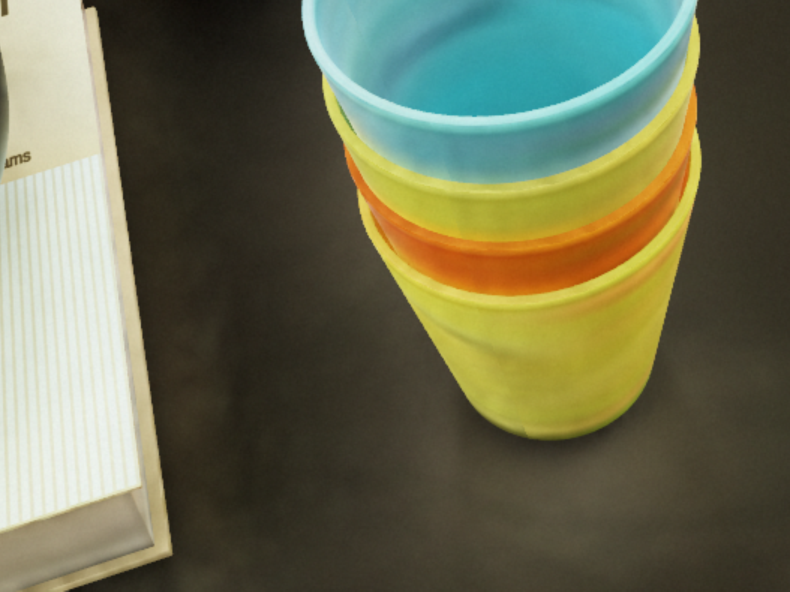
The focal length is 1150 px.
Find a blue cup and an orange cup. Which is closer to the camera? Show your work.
Blue cup: at (451, 86), depth ≈ 28.0 cm
Orange cup: at (490, 276), depth ≈ 23.9 cm
Compare the depths: 23.9 < 28.0
Closer to the camera: orange cup
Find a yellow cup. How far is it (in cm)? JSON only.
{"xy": [478, 216], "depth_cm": 22.2}
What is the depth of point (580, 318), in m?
0.25
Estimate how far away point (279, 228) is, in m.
0.38
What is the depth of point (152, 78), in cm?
43.3
